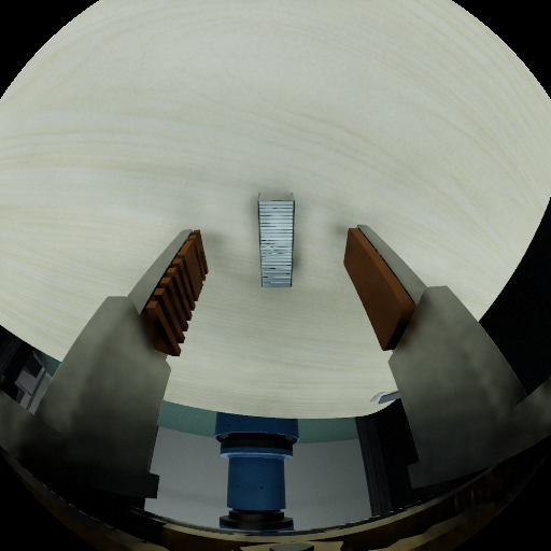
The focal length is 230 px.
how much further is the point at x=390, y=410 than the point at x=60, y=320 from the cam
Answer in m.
1.068 m.
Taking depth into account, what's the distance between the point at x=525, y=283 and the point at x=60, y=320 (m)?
1.233 m.
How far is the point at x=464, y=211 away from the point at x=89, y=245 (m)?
0.179 m.
